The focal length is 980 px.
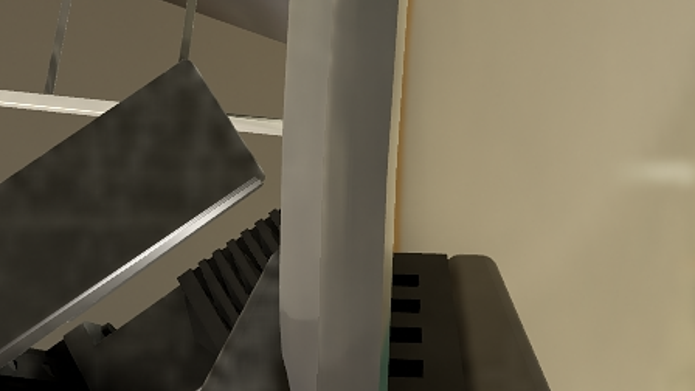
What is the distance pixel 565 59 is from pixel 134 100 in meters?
0.070

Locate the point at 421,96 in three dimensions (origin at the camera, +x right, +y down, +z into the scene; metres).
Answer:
(0.006, -0.008, 0.076)

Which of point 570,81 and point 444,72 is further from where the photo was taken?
point 570,81

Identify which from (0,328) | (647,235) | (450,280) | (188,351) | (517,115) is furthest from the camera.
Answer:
(188,351)

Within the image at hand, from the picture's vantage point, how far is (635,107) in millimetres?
148

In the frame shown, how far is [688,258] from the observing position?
213mm

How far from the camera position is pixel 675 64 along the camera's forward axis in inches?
6.86

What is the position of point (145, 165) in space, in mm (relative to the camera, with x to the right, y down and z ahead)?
(-31, -5, 148)

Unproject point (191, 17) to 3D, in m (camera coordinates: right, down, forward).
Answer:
(-0.063, -0.071, 0.393)

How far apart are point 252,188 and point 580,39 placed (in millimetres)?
54

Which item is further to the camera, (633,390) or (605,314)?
(633,390)

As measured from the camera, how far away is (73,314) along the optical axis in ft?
0.484

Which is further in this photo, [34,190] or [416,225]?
[34,190]

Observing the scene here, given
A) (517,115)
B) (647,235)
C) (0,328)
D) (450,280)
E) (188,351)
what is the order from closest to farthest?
1. (450,280)
2. (517,115)
3. (0,328)
4. (647,235)
5. (188,351)

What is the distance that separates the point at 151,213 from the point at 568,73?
0.215 ft

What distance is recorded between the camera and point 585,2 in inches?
4.58

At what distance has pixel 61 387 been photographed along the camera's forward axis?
22.9 cm

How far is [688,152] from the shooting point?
0.648 ft

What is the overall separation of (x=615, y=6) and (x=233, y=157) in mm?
58

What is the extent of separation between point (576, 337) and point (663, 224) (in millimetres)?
59

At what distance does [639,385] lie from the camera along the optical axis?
17.7 cm

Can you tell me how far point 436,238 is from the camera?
0.271ft
